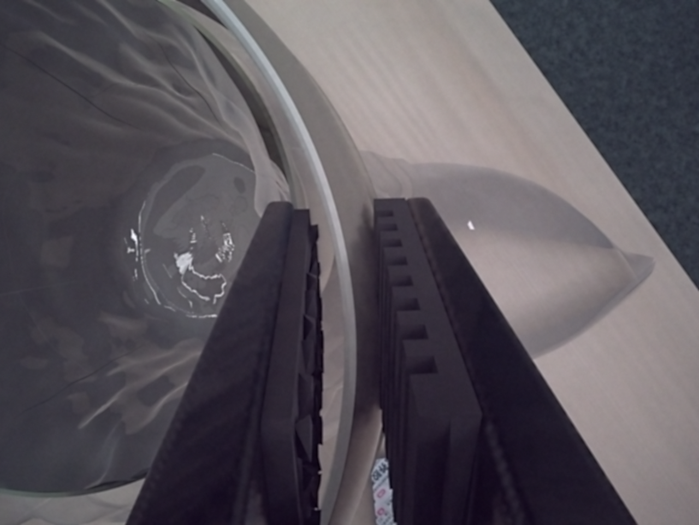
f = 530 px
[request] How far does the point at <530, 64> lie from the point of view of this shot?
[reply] 0.244 m.
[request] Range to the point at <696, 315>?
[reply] Somewhere near 0.243 m.
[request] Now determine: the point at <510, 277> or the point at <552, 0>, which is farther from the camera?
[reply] The point at <552, 0>, by depth.
